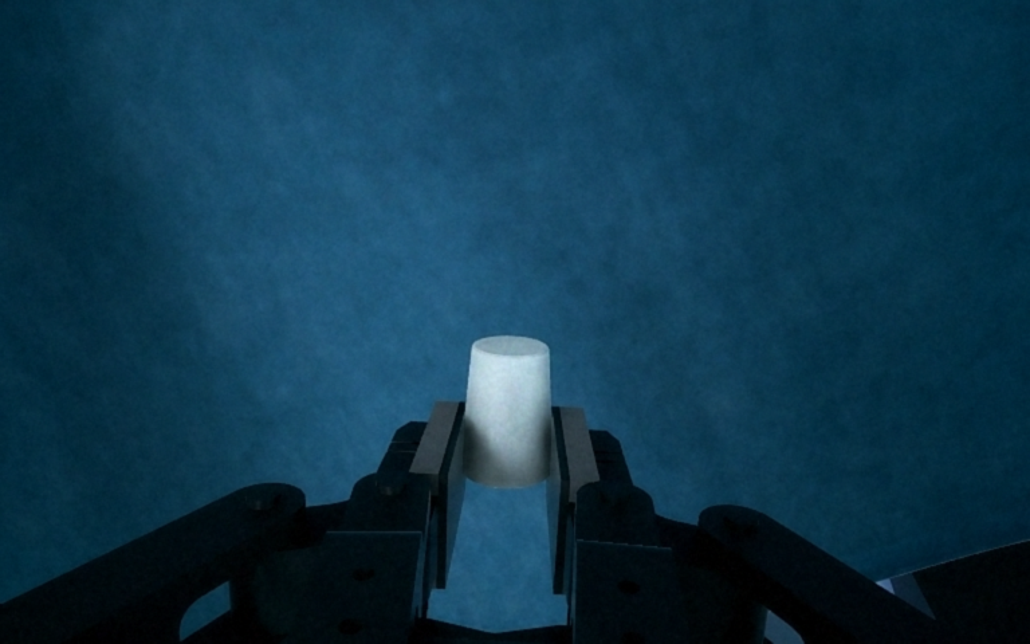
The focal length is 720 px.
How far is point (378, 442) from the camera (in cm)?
27.5
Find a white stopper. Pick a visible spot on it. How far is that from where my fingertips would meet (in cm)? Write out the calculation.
Where the fingertips would meet: at (506, 459), depth ~ 15.2 cm
White stopper: at (499, 399), depth ~ 14.0 cm
Ahead = object depth - fingertip depth = 14.0 - 15.2 = -1.2 cm
Right of the fingertips ~ -0.1 cm
Down from the fingertips ~ -1.4 cm
Total distance = sqrt(ahead**2 + right**2 + down**2) = sqrt((-1.2)**2 + (-0.1)**2 + (-1.4)**2) = 1.8 cm
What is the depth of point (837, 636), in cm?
8.5
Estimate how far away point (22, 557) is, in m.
0.329
